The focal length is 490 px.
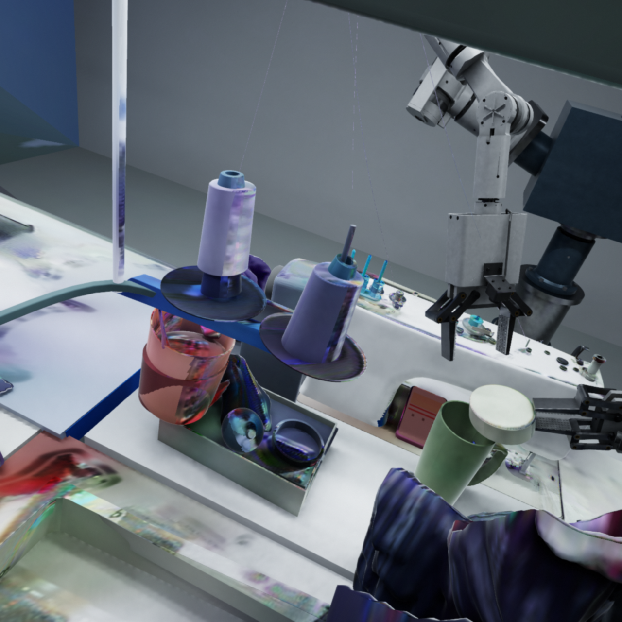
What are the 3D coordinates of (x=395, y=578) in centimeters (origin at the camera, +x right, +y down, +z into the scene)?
(8.2, 25.9, 47.9)

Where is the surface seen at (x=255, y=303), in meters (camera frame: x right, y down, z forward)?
(-0.072, -0.010, 0.636)

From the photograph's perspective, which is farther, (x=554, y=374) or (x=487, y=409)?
(x=554, y=374)

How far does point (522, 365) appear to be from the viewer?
79.4 centimetres

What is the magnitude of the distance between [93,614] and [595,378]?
0.823m

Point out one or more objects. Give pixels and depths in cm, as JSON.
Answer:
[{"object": "lilac thread cone", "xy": [231, 204], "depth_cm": 55.1}, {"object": "thread stand", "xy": [251, 302], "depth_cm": 63.4}]

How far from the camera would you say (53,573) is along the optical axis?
709mm

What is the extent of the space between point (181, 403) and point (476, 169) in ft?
1.693

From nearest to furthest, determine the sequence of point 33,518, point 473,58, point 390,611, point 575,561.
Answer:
point 575,561, point 390,611, point 473,58, point 33,518

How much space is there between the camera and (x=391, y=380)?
88.9 centimetres

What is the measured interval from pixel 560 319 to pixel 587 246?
185 mm

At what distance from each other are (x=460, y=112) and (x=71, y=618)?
1109mm

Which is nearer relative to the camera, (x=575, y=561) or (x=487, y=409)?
(x=575, y=561)

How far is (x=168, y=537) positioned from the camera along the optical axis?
2.306ft

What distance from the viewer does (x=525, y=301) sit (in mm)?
1173

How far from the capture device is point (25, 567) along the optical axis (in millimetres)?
708

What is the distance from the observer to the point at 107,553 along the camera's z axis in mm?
748

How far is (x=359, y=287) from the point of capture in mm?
537
